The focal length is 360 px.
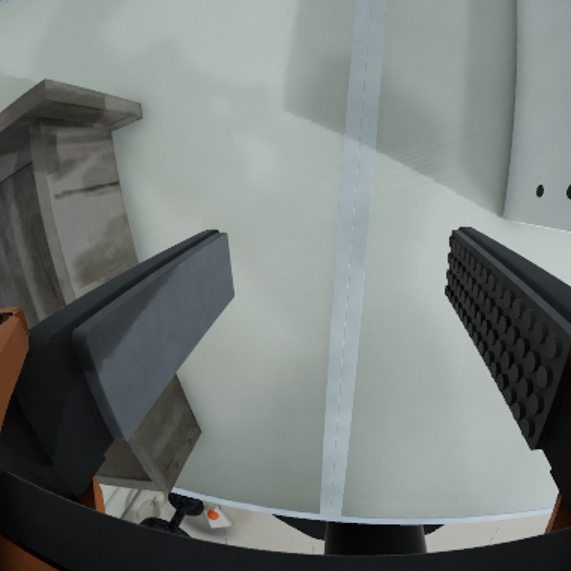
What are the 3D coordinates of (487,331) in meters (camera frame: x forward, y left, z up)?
(0.060, -0.039, -0.009)

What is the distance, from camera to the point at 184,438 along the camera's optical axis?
0.290 m

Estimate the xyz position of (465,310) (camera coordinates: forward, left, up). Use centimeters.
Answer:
(7.7, -4.3, -0.6)

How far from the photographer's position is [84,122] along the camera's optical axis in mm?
220

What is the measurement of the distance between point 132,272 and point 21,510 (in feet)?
0.177

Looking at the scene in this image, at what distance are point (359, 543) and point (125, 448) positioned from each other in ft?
1.042

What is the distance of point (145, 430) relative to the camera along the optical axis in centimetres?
24.3

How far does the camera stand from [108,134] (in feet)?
0.818

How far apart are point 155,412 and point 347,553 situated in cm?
32.3

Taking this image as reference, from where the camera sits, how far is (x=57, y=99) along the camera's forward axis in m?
0.166

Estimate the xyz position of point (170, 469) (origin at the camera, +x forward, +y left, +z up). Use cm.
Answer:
(25.7, 10.0, -14.8)

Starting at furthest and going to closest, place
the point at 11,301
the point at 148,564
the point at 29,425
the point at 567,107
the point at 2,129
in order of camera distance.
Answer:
the point at 11,301
the point at 2,129
the point at 567,107
the point at 29,425
the point at 148,564

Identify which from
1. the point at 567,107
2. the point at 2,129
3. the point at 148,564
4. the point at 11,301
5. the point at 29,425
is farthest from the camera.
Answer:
the point at 11,301

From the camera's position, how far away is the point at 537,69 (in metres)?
0.167

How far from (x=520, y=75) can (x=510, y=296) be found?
9.94 inches

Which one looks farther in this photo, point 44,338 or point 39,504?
point 44,338

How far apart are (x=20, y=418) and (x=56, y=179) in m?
0.214

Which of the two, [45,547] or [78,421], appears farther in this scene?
[78,421]

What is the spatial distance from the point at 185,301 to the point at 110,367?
0.094 ft

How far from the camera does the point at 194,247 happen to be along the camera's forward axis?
0.284 feet

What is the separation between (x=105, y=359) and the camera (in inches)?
1.93

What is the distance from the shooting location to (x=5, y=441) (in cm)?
3.8

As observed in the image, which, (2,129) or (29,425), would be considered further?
(2,129)
